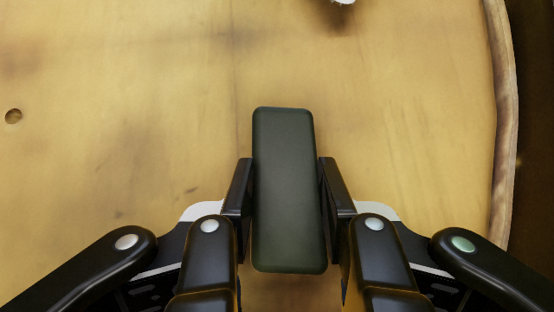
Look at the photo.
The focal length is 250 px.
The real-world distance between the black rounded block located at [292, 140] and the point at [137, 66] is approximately 10.1 centimeters.
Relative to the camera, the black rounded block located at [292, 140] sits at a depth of 10.9 centimeters.
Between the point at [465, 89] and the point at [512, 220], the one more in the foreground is the point at [512, 220].
